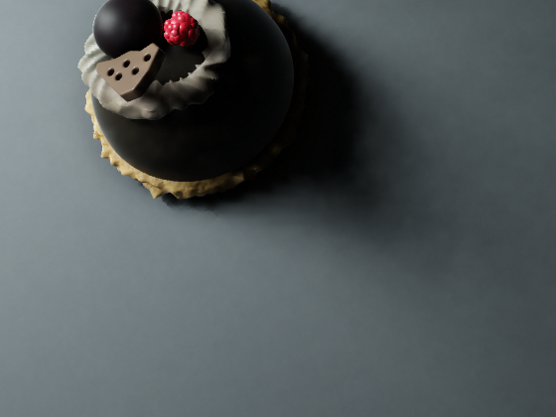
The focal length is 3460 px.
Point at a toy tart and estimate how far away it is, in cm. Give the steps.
Pixel: (159, 120)
Edge pixels: (82, 77), (304, 105)
Span in the image = sqrt((304 - 82)**2 + (105 - 77)**2) = 224 px
True span ~ 6.3 cm
Depth = focal length * true span / span in the image = 3460 * 6.3 / 224 = 97.3 cm
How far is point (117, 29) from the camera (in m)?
0.950
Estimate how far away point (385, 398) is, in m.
0.933
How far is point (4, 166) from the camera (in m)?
0.995
